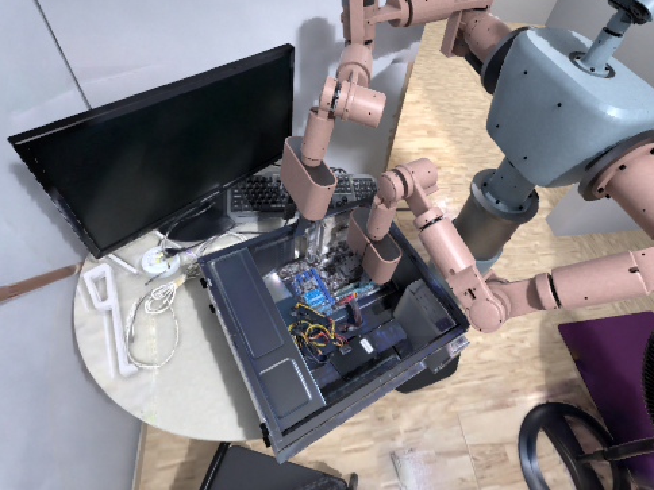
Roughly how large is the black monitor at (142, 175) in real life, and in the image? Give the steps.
True size ≈ 55.8 cm
Edge pixels: (55, 205), (291, 126)
Apparent size = sqrt((291 - 55)^2 + (205 - 126)^2) = 249 px
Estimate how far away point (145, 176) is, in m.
0.790
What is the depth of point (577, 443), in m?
1.542
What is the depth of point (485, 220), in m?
0.972
